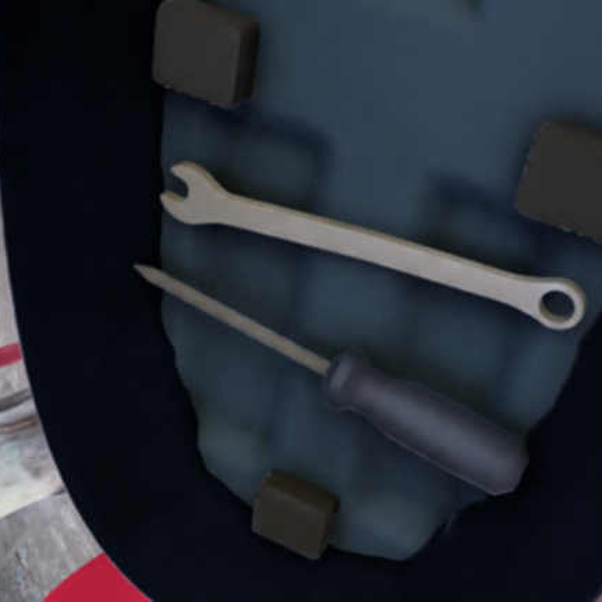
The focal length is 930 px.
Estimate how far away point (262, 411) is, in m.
0.362
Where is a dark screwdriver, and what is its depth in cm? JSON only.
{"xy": [457, 443], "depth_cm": 29.5}
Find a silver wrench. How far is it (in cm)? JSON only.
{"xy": [428, 265], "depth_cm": 28.9}
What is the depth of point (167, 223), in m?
0.329
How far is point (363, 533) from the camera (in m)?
0.356
